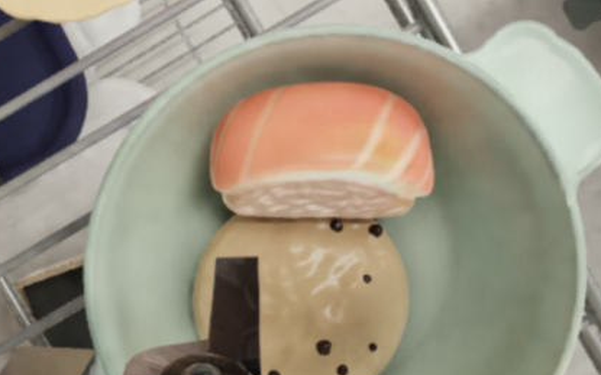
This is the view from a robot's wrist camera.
<question>Looking at this photo, what's the depth of the toy sushi located at x=290, y=149, in centimetres? Digits only.</question>
<answer>24.3</answer>
<question>Identify whichever of the spot at pixel x=89, y=171 and the spot at pixel x=303, y=356 lies farther from the camera.</question>
<answer>spot at pixel x=89, y=171</answer>
<question>What's the distance to the spot at pixel x=322, y=84 from the camera position, in centimetres? Digits only.</question>
<answer>25.6</answer>
<question>Estimate depth: the spot at pixel x=348, y=148. [centimetres] Digits only.</question>
<answer>24.4</answer>
<question>What distance is there between the toy sushi located at x=290, y=149 and the spot at pixel x=348, y=148, in centimetres? Digits only.</question>
<answer>1.4</answer>
<question>Please report the distance between the lens and the spot at pixel x=532, y=314. [centimetres] Digits only.</question>
<answer>25.8</answer>
